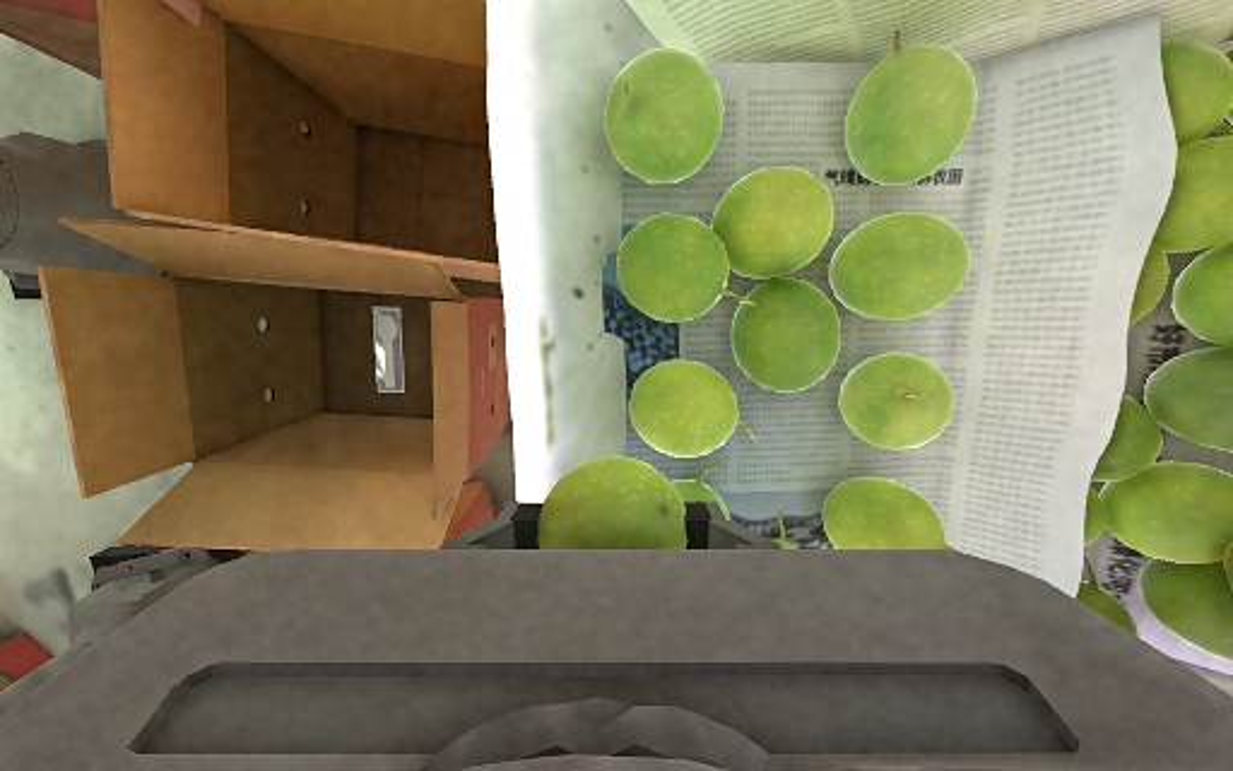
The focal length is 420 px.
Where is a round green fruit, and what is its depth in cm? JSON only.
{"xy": [887, 413], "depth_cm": 21.1}
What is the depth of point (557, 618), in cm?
8.5
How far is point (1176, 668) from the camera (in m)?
0.067
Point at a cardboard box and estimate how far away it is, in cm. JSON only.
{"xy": [138, 338], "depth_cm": 34.3}
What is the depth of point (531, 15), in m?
0.174
